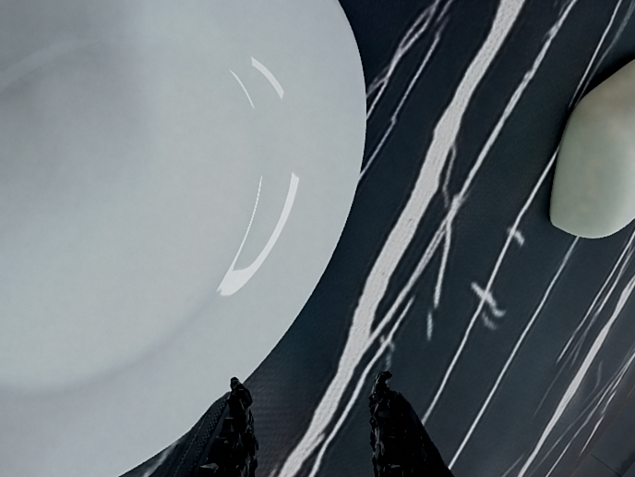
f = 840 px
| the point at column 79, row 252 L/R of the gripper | left |
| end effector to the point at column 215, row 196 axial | 0.082 m |
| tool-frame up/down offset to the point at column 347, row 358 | down 0.108 m |
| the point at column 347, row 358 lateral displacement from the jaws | right 0.004 m |
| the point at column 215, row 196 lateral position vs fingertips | left 0.030 m |
